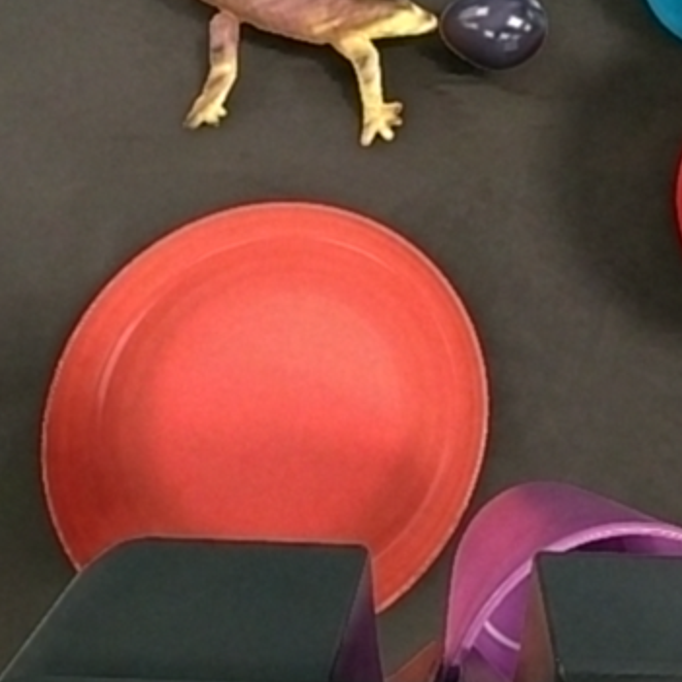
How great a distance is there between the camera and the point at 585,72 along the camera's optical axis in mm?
317

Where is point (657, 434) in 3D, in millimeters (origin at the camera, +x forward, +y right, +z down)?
(289, 152, 44)

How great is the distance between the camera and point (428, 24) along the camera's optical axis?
30.3 centimetres

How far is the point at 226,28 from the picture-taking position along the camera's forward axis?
12.42 inches

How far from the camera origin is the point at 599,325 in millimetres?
299

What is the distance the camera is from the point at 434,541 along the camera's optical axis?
0.918 ft

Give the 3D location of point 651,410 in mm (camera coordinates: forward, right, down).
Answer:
(291, 151, 33)

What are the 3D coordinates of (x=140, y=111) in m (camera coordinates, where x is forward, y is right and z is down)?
(0.342, -0.101, -0.123)

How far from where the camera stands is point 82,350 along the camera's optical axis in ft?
1.015

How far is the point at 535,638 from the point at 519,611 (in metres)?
0.175

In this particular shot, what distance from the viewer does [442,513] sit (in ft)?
0.938

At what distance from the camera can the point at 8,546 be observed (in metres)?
0.319

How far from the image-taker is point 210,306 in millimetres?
319
